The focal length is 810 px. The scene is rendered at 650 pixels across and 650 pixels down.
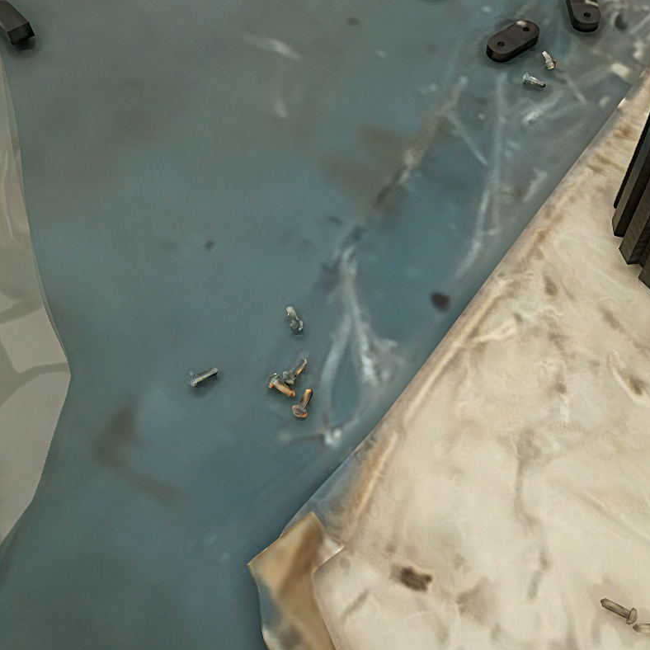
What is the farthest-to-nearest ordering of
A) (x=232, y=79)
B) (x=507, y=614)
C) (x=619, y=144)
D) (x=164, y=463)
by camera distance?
(x=232, y=79) > (x=619, y=144) > (x=164, y=463) > (x=507, y=614)

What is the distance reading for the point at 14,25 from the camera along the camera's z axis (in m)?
0.27

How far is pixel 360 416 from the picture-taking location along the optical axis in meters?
0.21

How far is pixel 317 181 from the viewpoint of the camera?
247 mm

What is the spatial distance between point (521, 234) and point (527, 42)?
0.08 metres

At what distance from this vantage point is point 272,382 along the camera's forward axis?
8.28 inches

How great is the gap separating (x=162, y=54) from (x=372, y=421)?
6.00 inches

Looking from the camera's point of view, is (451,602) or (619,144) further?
(619,144)

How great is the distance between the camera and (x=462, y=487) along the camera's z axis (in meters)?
0.19

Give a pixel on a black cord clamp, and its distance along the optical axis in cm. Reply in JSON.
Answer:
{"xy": [589, 9], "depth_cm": 27.5}

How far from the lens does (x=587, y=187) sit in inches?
9.33

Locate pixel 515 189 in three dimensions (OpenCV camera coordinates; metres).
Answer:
(0.058, -0.042, 0.242)

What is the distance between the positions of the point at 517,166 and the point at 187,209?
10.2 cm

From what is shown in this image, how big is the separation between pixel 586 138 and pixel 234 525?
160 millimetres

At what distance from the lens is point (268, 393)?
0.699 ft

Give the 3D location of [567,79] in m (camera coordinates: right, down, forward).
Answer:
(0.082, -0.083, 0.264)

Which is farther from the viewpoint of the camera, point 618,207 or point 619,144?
point 619,144

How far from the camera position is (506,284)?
0.727ft
